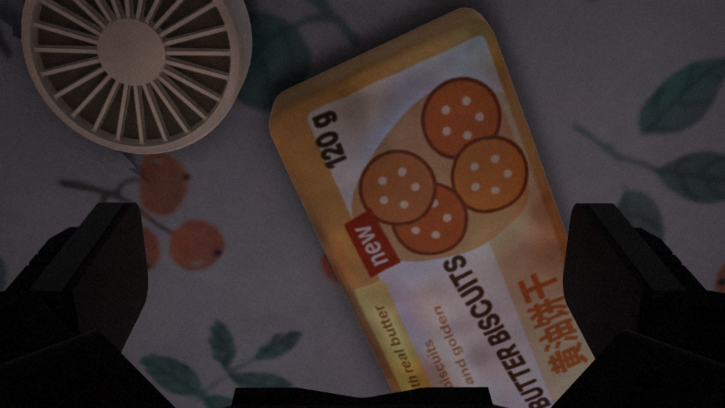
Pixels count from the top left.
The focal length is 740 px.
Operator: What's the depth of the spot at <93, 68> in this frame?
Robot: Roughly 21.2 cm
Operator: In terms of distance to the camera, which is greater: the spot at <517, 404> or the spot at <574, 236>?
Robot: The spot at <517, 404>
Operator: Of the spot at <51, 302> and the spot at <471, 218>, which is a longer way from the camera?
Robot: The spot at <471, 218>
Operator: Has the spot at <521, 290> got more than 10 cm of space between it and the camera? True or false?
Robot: True
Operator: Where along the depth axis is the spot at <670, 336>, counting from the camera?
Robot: Roughly 9.8 cm
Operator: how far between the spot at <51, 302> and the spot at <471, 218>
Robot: Roughly 15.3 cm
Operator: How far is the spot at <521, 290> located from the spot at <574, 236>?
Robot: Roughly 11.0 cm
